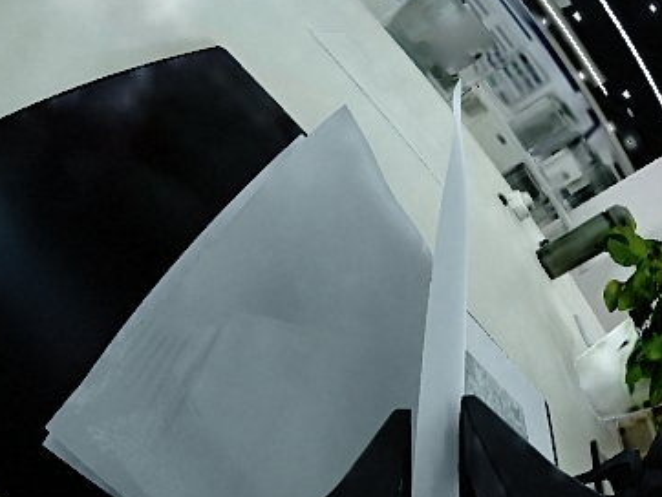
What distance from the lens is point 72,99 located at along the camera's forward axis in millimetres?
191

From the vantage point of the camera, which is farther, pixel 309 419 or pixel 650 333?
pixel 650 333

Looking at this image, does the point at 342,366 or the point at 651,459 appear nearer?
the point at 342,366

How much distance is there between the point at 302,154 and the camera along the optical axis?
0.846ft

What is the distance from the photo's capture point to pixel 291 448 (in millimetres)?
165

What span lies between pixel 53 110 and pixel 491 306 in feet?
1.47

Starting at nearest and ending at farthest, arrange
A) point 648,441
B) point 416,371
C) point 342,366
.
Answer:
point 342,366 < point 416,371 < point 648,441

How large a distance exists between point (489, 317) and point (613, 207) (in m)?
0.58

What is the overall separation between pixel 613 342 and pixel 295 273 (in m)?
0.62

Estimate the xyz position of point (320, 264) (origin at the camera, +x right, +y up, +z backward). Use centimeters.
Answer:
(-0.5, -0.8, -23.0)

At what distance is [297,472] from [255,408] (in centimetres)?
3.1

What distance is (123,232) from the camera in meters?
0.18

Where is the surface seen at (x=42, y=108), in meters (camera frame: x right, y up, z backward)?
(-0.135, 0.068, -0.174)

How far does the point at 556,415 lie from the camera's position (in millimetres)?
450

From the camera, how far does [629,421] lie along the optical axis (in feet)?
2.20

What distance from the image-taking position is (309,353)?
197 mm

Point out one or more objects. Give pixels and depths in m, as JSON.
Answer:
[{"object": "thermos bottle", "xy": [555, 258], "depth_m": 0.871}]

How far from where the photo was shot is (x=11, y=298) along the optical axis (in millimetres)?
125
